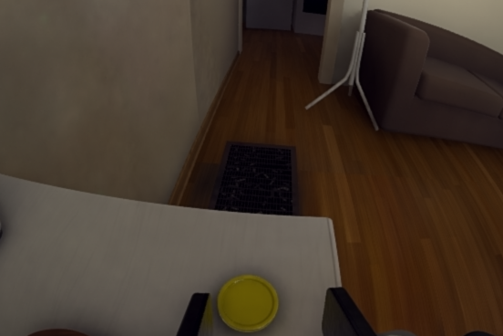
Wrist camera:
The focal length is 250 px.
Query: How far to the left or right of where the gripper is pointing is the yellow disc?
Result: Approximately 0.005 meters left.
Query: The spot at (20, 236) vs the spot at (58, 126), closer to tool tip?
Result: Looks like the spot at (20, 236).
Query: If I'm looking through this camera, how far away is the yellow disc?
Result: I'd estimate 0.119 meters.
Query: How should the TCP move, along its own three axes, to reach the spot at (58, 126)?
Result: Move 0.334 meters left, 0.103 meters up and 0.263 meters forward.
